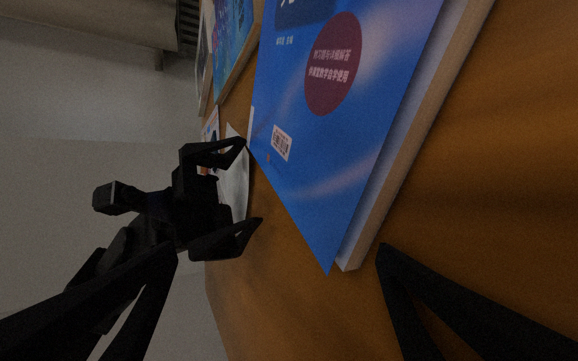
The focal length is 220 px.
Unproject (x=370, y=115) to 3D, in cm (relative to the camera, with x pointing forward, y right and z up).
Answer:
(9.1, 3.4, 2.7)

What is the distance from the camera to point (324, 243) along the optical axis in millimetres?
120

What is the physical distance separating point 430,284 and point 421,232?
31 millimetres

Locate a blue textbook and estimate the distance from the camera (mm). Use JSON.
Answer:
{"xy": [370, 88], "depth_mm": 91}

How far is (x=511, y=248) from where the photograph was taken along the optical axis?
0.072m

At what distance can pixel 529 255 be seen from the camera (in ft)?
0.225

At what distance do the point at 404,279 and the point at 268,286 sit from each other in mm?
206

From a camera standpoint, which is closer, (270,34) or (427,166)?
(427,166)

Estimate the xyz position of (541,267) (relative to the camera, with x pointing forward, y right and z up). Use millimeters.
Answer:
(67, 76, -26)

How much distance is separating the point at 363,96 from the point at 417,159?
0.038 meters

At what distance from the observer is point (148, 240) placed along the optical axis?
0.294 m

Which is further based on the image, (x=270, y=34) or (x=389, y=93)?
(x=270, y=34)

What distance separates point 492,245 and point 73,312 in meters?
0.128

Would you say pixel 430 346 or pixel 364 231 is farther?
pixel 364 231

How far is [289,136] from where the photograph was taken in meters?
0.162

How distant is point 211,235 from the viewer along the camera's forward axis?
0.736 ft

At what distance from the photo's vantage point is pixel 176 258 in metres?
0.106

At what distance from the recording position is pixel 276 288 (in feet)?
0.778
